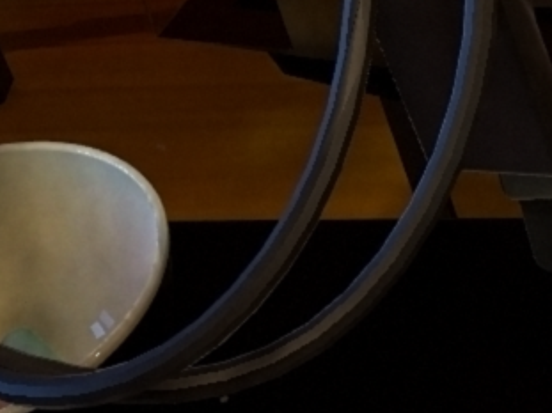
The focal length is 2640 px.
<question>Find the distance between the spot at x=327, y=259 and the camera. (Unit: metres) A rough figure will do. Reply in plain English.</question>
<answer>The camera is 0.77m from the spot at x=327, y=259.</answer>
<question>I need the actual distance from the spot at x=47, y=289 to the spot at x=229, y=119, not the on-screen one. (Unit: metres) A rough figure will do. Reply in plain English.</question>
<answer>1.34m</answer>
<question>Find out if the spot at x=96, y=330 is farther than 0.9m from the camera</question>
<answer>No.</answer>
<question>Which sits further from the lens, the spot at x=94, y=238 or the spot at x=229, y=119? Reply in plain English.</question>
<answer>The spot at x=229, y=119.</answer>
<question>how far between the spot at x=105, y=52 and the spot at x=327, y=259
(Unit: metres) A rough figure will do. Reply in plain English.</question>
<answer>About 1.46m.</answer>
<question>Which is closest to the camera between the spot at x=105, y=52 and the spot at x=47, y=289? Reply in plain English.</question>
<answer>Looks like the spot at x=47, y=289.</answer>
